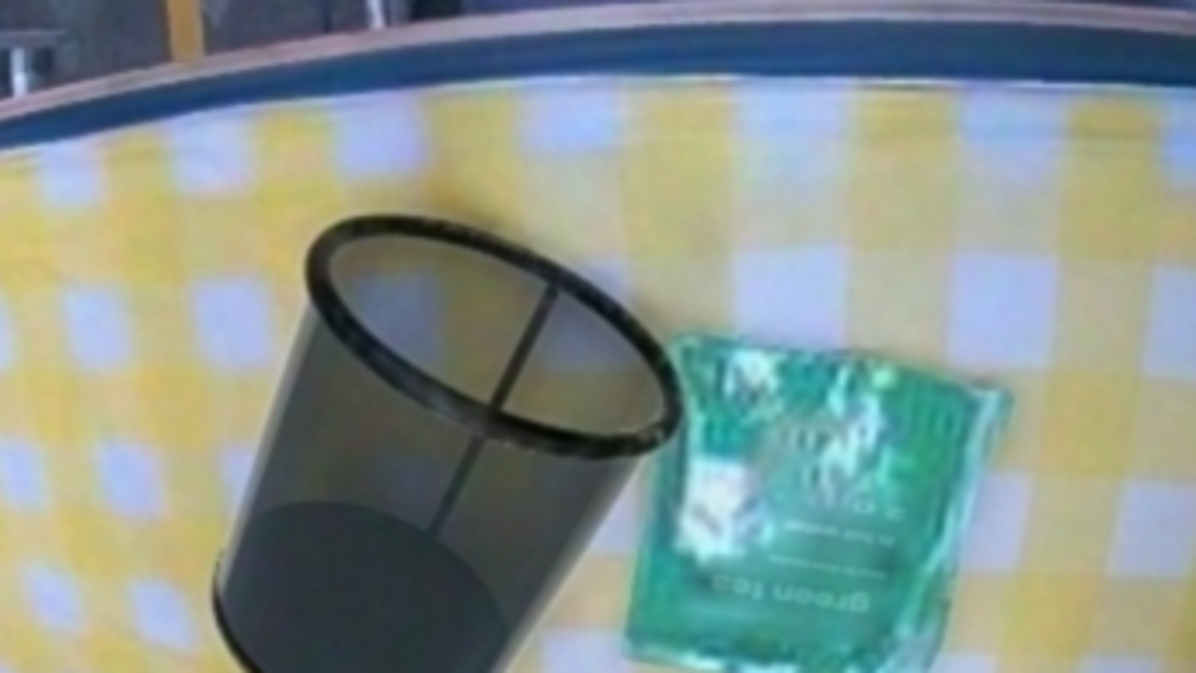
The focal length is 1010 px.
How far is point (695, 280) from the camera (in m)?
0.244
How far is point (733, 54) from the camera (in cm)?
21.8
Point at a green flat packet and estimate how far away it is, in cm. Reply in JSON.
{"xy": [842, 566], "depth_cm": 25.6}
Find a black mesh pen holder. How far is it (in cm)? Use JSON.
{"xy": [364, 503], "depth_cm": 19.8}
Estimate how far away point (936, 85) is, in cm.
20.5
